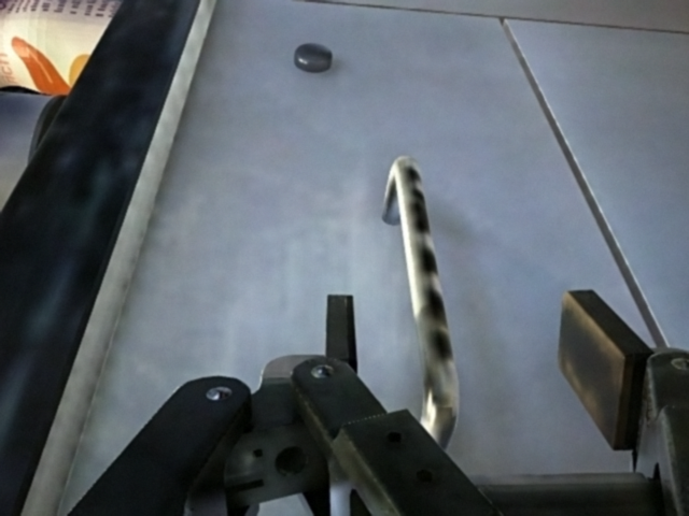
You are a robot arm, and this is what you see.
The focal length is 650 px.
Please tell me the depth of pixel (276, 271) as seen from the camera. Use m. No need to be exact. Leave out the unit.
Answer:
0.21
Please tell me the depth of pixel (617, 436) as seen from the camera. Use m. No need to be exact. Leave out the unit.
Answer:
0.13
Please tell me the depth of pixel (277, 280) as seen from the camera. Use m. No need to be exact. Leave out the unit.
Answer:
0.21
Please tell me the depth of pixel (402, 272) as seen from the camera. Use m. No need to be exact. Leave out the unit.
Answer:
0.22
